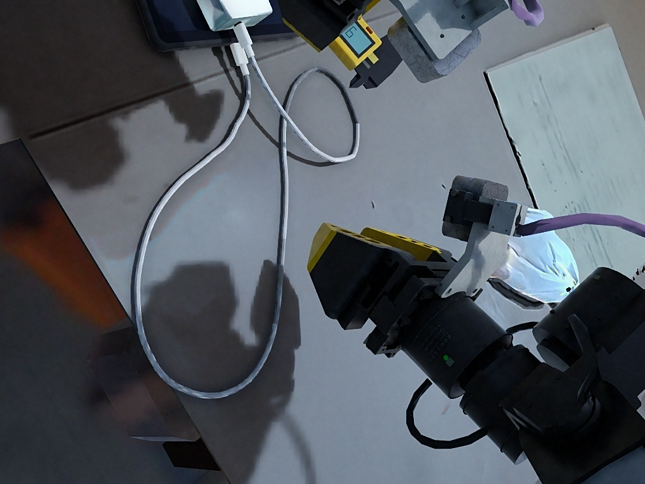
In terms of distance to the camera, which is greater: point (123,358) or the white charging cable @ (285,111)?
Point (123,358).
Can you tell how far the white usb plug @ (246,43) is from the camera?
Approx. 56.5 centimeters.
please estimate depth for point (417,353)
Approx. 45.5 centimeters.
